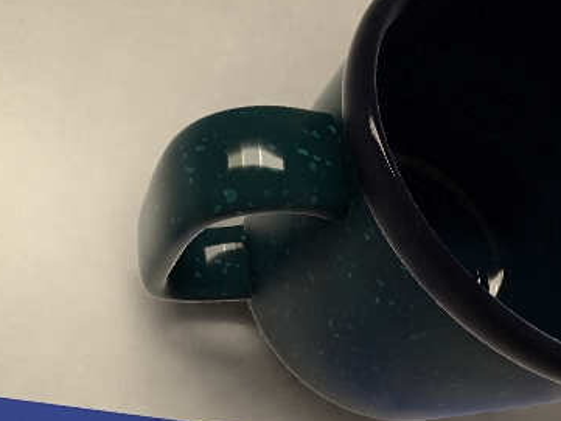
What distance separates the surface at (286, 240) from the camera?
146 mm.
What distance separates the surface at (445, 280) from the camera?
101 mm.
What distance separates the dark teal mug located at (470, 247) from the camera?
208 mm.
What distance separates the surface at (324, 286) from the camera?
135 mm.
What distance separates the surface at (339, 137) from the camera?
119 mm.
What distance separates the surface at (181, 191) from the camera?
115 mm.
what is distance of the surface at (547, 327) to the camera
181 mm.
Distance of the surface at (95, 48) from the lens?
202 mm.
